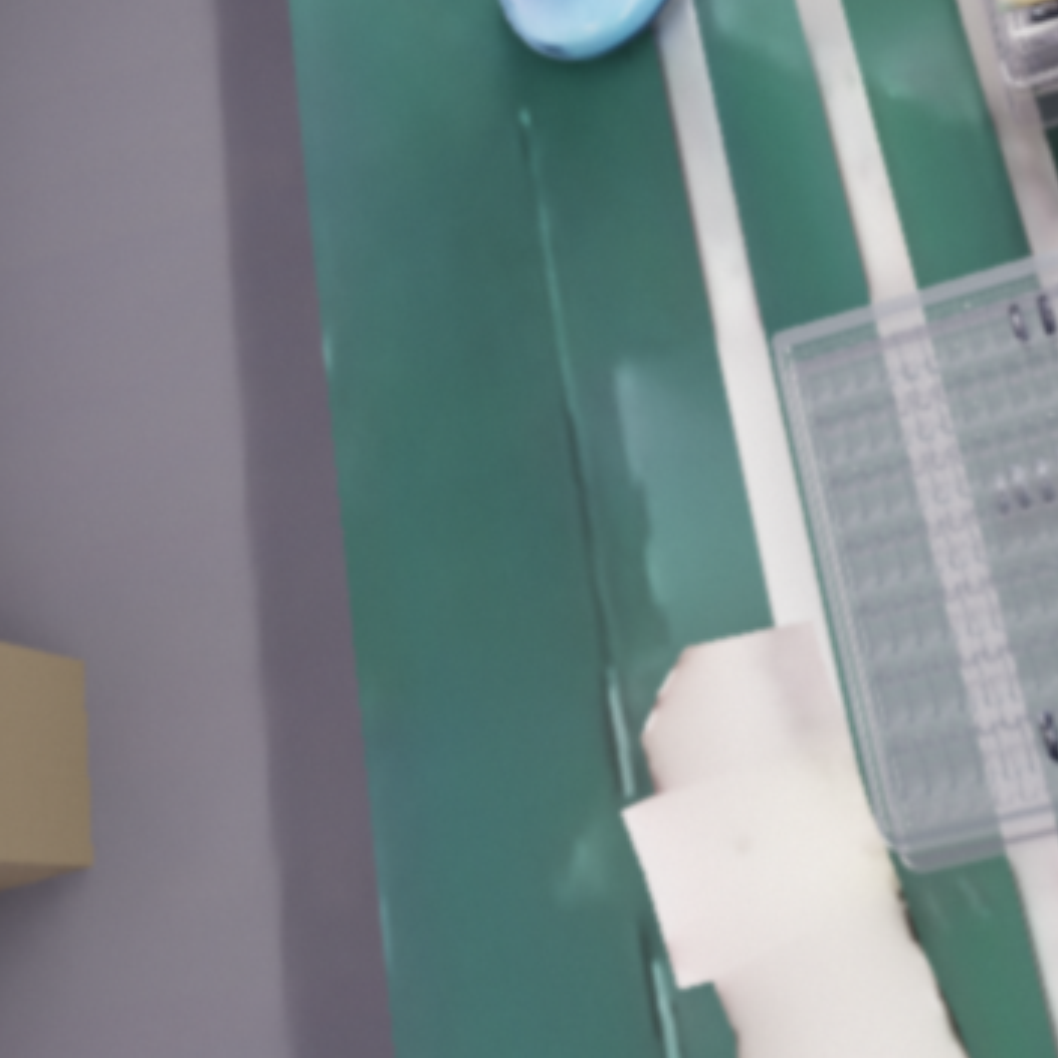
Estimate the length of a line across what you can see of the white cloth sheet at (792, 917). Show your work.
True span ≈ 19.4 cm
Opposite edges: (672, 961), (898, 879)
Span in the image = √((898 - 672)² + (961 - 879)²) = 240 px
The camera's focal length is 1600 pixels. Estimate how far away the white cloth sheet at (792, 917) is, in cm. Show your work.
Distance from the camera = focal length · true span / span in the image = 1600 · 19.4 / 240 = 129.3 cm
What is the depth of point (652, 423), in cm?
143.7
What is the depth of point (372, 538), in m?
1.49
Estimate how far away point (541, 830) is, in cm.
134.7
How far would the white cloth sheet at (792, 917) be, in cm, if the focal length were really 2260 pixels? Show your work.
Distance from the camera = focal length · true span / span in the image = 2260 · 19.4 / 240 = 182.7 cm
